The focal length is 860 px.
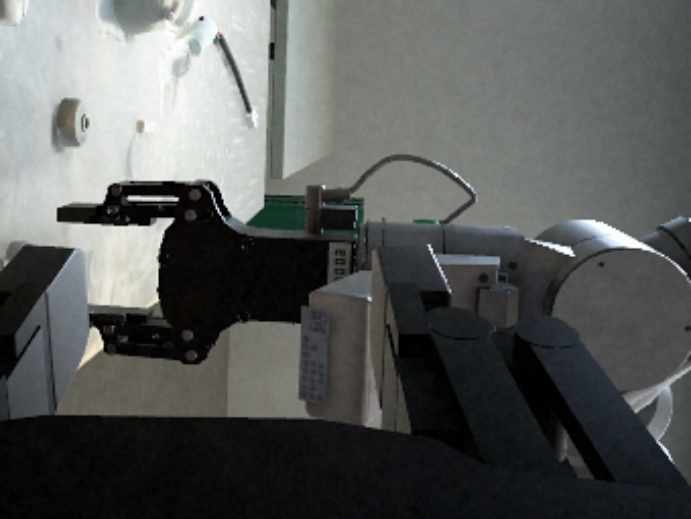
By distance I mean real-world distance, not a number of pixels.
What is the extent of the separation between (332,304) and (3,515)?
0.233 m

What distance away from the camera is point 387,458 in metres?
0.072

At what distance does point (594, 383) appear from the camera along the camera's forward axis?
0.299 feet

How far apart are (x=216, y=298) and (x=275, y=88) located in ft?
4.411

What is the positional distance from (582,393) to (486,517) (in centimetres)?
2.7

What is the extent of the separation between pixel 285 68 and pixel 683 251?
138.2cm

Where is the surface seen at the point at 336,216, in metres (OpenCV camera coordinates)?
(-0.005, -0.021, 0.422)

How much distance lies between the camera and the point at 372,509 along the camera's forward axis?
6.6cm

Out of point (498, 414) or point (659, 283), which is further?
point (659, 283)

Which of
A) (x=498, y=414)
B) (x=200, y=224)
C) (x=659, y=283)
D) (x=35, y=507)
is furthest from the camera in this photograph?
(x=200, y=224)

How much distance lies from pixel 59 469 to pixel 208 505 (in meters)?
0.013

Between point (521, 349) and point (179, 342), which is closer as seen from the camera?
point (521, 349)

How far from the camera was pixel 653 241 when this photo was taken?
1.384 feet

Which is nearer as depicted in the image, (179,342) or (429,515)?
(429,515)

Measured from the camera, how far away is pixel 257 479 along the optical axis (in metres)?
0.069

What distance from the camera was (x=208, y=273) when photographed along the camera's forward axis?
16.61 inches

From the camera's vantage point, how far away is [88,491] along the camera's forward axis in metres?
0.067

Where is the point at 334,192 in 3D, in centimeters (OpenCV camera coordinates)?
(-0.6, -3.3, 42.3)

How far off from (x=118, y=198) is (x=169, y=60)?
12.69 inches

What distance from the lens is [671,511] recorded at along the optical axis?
6.8cm

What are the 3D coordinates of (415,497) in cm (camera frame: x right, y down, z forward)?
(0.5, 1.8, 6.8)

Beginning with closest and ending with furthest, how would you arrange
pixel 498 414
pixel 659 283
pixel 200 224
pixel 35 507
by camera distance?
1. pixel 35 507
2. pixel 498 414
3. pixel 659 283
4. pixel 200 224

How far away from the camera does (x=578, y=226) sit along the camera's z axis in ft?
1.451
